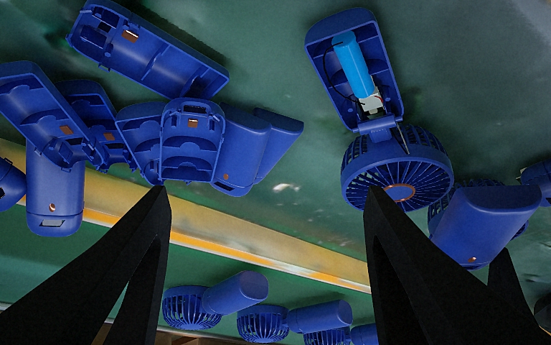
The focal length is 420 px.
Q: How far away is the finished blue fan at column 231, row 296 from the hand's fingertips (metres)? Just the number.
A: 0.379
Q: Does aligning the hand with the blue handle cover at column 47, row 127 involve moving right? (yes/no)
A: no
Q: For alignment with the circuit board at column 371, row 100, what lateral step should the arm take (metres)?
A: 0.068 to the right
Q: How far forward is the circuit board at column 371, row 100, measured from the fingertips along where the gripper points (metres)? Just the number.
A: 0.149
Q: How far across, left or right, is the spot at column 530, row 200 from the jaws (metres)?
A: 0.133 to the right
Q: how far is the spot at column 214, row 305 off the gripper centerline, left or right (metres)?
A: 0.071 to the left
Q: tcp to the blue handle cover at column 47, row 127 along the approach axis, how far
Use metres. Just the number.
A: 0.154
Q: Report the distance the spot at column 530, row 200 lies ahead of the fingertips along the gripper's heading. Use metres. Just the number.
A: 0.056
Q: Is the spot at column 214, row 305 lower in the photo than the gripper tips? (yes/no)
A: yes
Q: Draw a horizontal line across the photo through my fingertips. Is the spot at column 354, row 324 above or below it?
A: below
